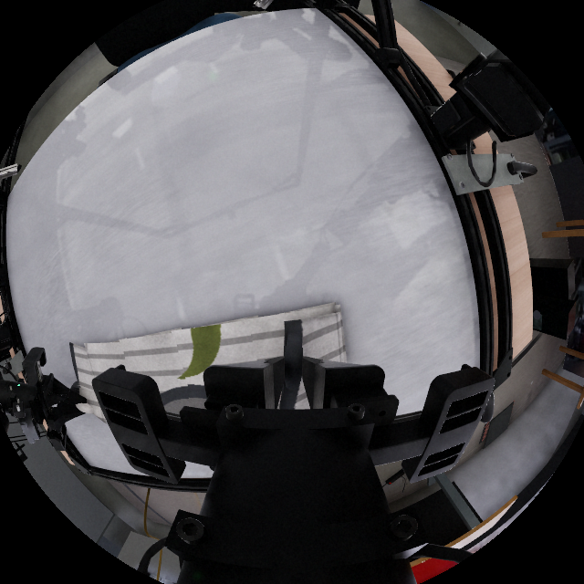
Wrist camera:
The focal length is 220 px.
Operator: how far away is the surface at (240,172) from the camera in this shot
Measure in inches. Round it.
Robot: 8
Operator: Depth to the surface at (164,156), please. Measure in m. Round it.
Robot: 0.19
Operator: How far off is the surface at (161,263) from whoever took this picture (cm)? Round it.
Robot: 21
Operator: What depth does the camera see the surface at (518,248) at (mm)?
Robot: 220
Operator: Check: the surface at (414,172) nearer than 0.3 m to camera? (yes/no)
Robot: yes
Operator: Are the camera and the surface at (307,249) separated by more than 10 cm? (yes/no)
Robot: yes
